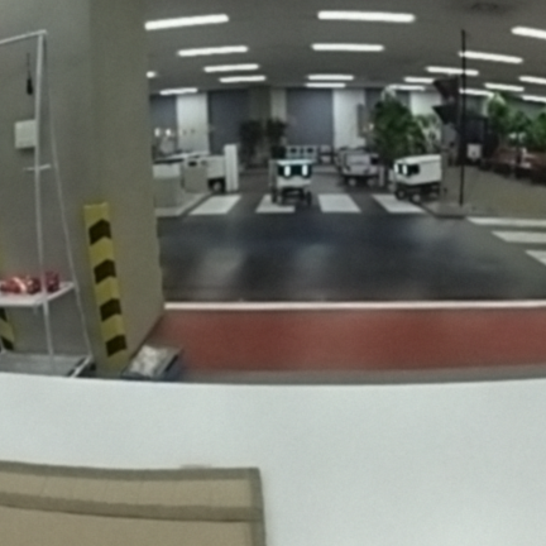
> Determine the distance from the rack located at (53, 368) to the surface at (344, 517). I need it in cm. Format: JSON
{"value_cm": 178.2}
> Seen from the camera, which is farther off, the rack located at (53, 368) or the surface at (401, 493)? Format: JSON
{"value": "rack located at (53, 368)"}
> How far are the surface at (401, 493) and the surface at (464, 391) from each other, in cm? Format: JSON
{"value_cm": 18.5}
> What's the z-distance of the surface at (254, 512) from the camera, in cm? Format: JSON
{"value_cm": 32.7}
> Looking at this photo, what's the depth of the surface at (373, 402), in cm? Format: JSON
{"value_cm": 48.0}
